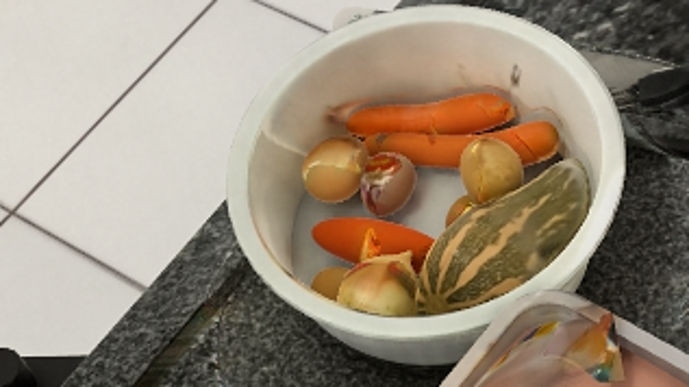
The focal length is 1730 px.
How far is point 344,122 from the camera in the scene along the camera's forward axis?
4.002ft

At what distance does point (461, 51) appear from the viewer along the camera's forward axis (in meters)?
1.188

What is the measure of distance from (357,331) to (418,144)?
194 millimetres

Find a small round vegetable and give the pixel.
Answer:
(394, 181)

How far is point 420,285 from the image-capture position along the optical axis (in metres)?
1.093

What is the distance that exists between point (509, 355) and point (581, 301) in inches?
2.09

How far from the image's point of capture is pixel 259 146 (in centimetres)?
114.7

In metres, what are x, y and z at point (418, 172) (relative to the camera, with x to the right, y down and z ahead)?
(0.052, -0.014, 1.212)

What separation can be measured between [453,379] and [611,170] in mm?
178

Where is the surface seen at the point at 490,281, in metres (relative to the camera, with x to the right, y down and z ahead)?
(0.090, 0.055, 1.070)

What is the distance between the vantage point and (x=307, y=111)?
1.188 meters

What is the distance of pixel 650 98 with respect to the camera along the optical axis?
47.45 inches

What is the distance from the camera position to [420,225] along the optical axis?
118.8 cm

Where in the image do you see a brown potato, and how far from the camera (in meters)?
[492,161], 1.140 meters

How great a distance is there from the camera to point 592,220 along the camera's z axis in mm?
1061
